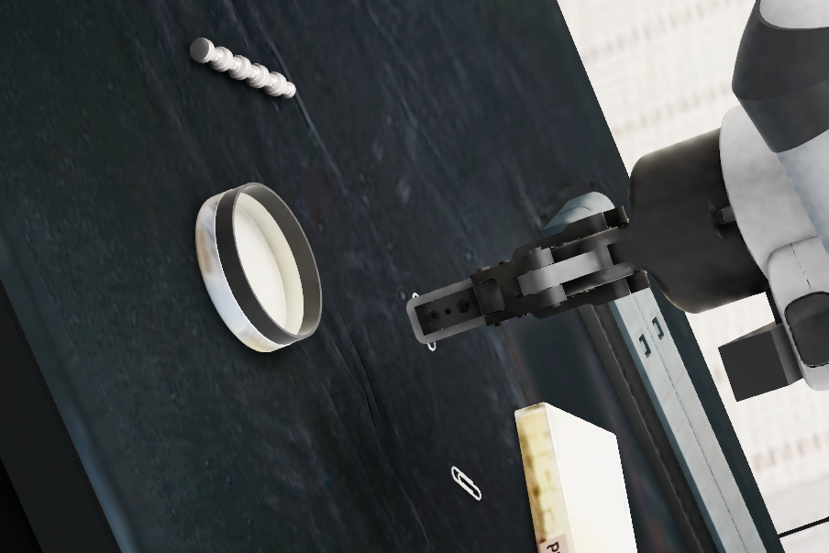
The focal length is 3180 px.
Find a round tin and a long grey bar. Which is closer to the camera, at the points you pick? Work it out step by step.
Round tin: pixel (252, 279), depth ≈ 142.0 cm
Long grey bar: pixel (673, 457), depth ≈ 177.1 cm
Compare the depths: 142.0 < 177.1
Answer: round tin
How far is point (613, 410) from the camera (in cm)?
175.4
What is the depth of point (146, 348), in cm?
131.8
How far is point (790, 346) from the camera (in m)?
1.374
